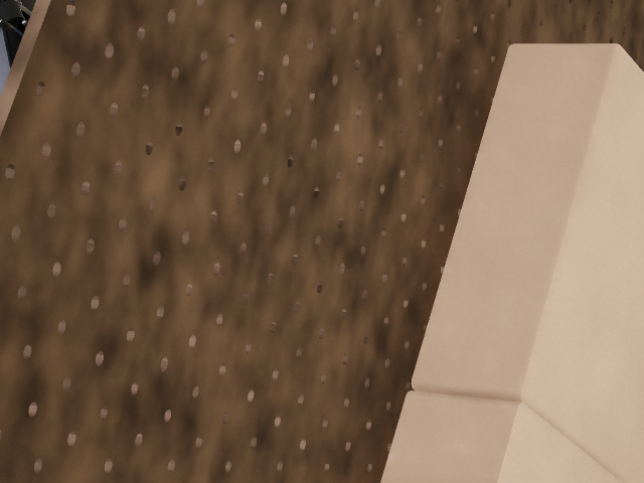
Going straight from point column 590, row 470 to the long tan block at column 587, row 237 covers 9.1 cm.
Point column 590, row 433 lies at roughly 87.1 cm from the camera.
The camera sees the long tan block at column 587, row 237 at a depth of 86.1 cm.
